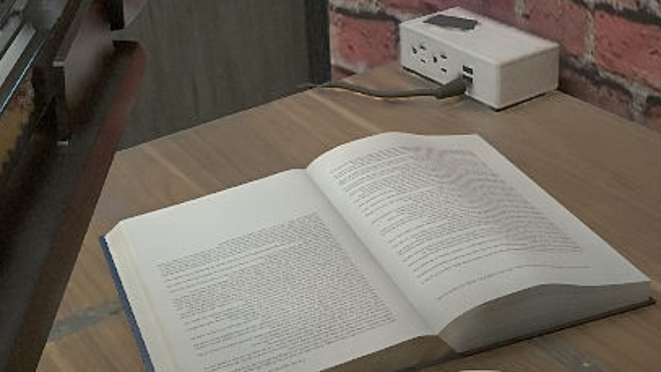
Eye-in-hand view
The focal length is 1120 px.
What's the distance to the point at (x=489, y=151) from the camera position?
~870 millimetres

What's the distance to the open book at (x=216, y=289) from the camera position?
~729 millimetres

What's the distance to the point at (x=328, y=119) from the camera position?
~984 millimetres

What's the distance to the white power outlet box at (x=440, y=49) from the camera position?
~1010 millimetres

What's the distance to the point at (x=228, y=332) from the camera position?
~688 millimetres

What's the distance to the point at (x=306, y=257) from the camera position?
~747 millimetres

